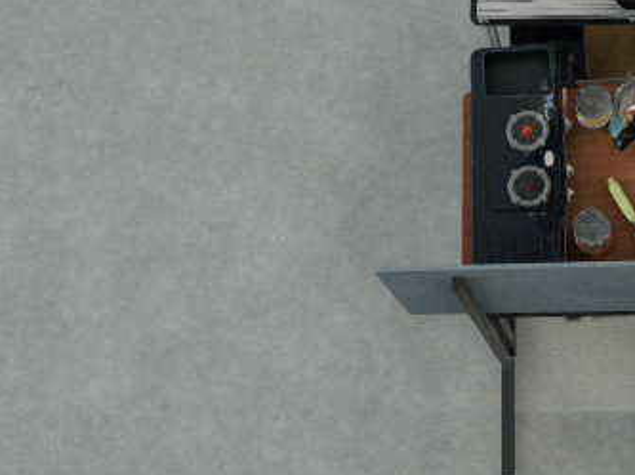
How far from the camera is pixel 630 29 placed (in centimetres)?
289.4

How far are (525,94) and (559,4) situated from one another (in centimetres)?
21.7

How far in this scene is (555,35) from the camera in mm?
2617

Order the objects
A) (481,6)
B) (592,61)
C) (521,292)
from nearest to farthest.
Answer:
(521,292), (481,6), (592,61)

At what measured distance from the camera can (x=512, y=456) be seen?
2.855 metres

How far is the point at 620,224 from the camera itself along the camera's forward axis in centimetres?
225.8

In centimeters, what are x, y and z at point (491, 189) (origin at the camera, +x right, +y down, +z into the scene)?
(32.6, -8.9, 228.8)

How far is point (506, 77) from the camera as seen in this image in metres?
2.374

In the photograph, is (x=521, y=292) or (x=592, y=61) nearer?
(x=521, y=292)

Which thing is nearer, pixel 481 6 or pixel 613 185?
pixel 613 185

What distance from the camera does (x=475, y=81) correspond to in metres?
2.355

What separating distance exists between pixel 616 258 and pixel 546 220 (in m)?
0.149

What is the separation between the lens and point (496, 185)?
2287 millimetres

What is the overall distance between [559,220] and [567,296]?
0.142 m

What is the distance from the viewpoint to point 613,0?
2377 mm

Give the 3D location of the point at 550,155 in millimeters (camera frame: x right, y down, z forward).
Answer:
(435, -153, 2272)

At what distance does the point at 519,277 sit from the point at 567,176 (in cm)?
28.6

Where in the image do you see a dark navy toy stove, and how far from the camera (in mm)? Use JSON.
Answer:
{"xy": [532, 123], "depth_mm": 2298}
